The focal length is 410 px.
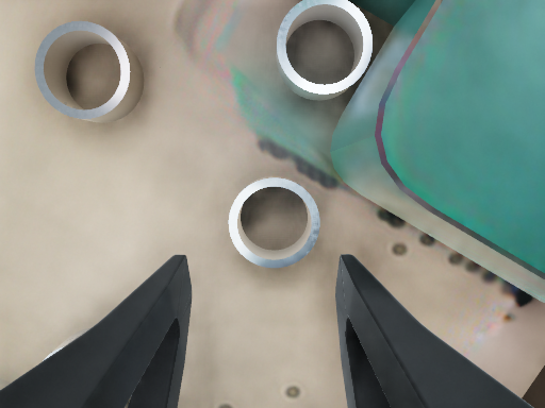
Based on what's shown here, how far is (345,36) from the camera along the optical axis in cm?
11.1

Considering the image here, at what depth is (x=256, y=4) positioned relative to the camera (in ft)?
0.360

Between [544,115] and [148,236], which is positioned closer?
[544,115]

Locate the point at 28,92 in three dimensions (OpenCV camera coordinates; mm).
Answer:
(-67, -31, 112)

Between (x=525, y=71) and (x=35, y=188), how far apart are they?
119 mm

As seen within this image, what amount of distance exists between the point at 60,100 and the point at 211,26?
0.044 meters

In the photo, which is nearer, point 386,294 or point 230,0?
point 386,294

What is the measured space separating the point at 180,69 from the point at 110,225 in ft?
0.158

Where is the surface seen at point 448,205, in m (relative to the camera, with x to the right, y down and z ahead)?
(0.028, 0.000, 0.064)

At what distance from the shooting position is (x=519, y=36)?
0.204 ft

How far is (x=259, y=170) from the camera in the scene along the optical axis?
115mm

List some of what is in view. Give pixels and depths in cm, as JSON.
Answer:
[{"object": "silver ring", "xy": [282, 257], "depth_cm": 10.7}]

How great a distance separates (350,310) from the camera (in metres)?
0.084

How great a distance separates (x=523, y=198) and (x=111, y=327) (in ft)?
0.223

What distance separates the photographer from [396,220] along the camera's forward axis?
0.381 feet

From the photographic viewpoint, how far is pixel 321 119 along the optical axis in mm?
113

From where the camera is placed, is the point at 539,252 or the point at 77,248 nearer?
the point at 539,252

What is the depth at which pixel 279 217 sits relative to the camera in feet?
0.381
